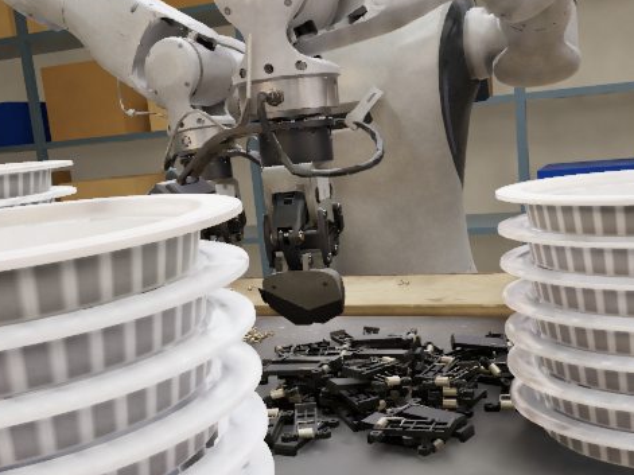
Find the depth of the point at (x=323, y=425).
It's roughly 50.7 cm from the lens.
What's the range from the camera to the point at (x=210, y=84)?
Somewhere near 92.7 cm.
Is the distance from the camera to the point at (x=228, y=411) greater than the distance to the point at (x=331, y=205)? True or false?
False.
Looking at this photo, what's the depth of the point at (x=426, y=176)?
It's about 107.9 cm away.
